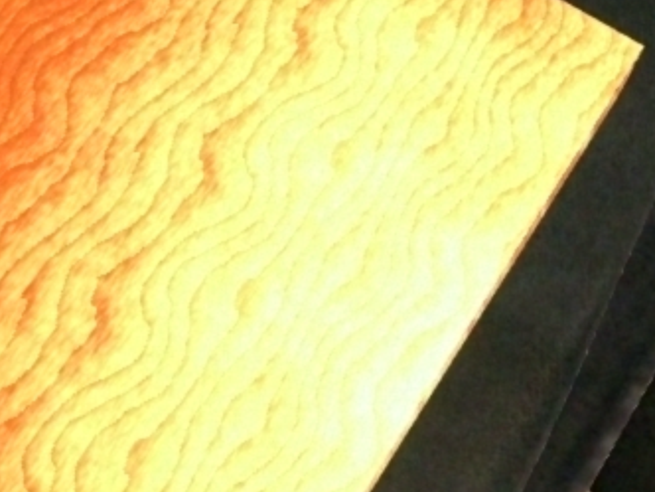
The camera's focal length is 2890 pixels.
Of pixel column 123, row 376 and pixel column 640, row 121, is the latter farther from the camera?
yes
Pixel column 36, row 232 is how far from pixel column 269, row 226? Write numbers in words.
six centimetres
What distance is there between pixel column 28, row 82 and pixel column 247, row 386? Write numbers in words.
eleven centimetres
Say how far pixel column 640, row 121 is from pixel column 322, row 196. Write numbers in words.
twenty-four centimetres
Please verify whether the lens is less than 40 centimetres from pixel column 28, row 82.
no
